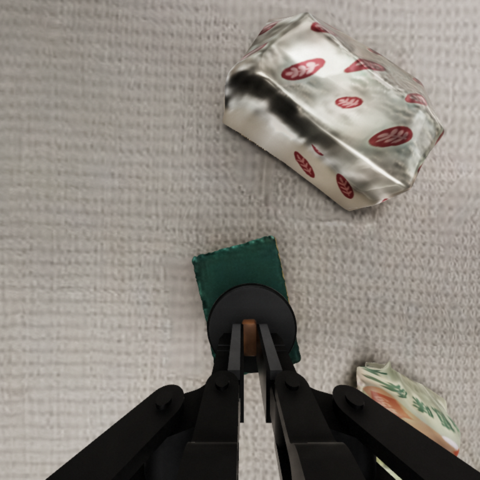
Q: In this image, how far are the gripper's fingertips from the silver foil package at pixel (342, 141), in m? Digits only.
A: 0.144
